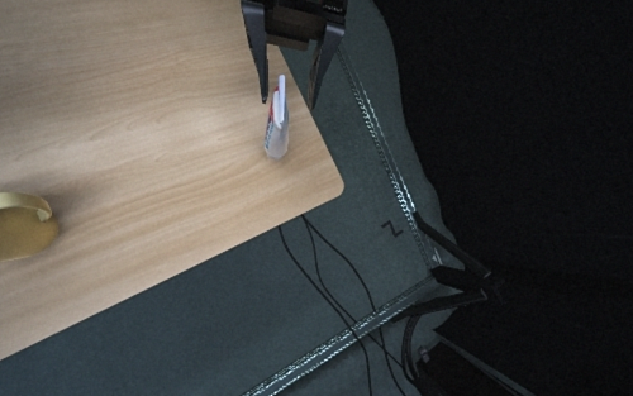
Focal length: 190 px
Find the distance between the white toothpaste tube at <276, 138> and the camera. Give it in mm.
~249 mm
Find the distance between the point at <408, 268> and the camera. Give it in mm.
~1056 mm
Find the distance between the point at <99, 271> and the camera. Give it in mm.
~267 mm
Find the distance between the point at <614, 175> and the camera. Give it in mm.
~555 mm
Find the distance between the point at <153, 167> and the camera. Give it in mm.
~301 mm
Find the distance between the point at <313, 310> and the camera. Give it in mm.
~920 mm
Quick one: depth of the point at <143, 243>, in mm?
~284 mm
What's the z-distance of the point at <613, 98> from the camera, in mm?
~505 mm
